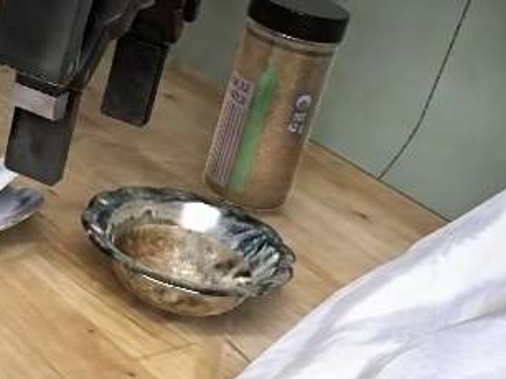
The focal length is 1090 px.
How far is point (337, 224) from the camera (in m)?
0.572
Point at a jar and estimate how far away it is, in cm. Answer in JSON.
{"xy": [274, 144], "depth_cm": 54.0}
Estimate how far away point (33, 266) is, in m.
0.455
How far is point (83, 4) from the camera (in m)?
0.346
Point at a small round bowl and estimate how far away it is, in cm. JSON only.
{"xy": [165, 269], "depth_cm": 47.6}
